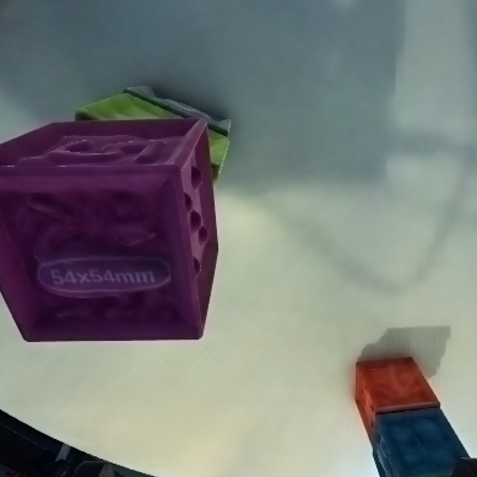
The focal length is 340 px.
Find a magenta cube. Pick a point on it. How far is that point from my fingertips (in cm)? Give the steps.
Where the fingertips would meet: at (279, 435), depth ≈ 9.9 cm
Magenta cube: at (55, 247), depth ≈ 9.0 cm
Forward = object depth - fingertip depth = 9.0 - 9.9 = -0.9 cm
Right of the fingertips ≈ -6.0 cm
Down from the fingertips ≈ -5.5 cm
Straight-line distance = √(forward² + right² + down²) = √((-0.9)² + (-6.0)² + (-5.5)²) = 8.2 cm
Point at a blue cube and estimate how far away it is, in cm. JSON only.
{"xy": [413, 440], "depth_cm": 26.2}
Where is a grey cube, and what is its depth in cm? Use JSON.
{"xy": [183, 109], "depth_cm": 18.9}
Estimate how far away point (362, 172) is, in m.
0.24
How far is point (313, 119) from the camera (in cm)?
22.7
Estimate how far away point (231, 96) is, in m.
0.22
